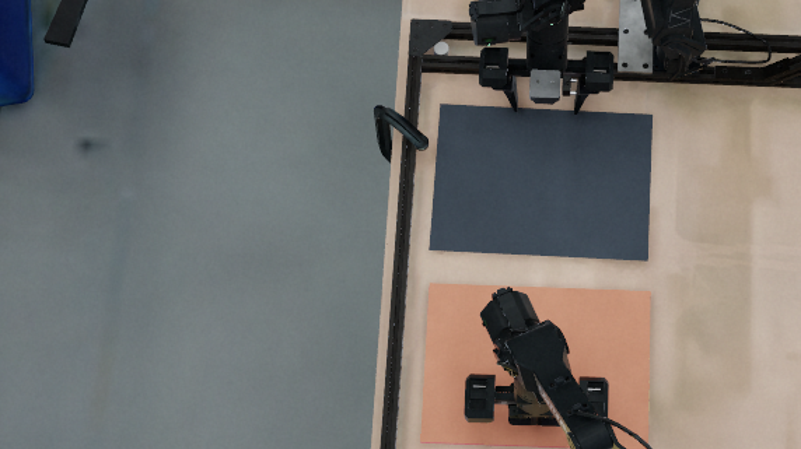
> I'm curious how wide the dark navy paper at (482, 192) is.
0.30 metres.
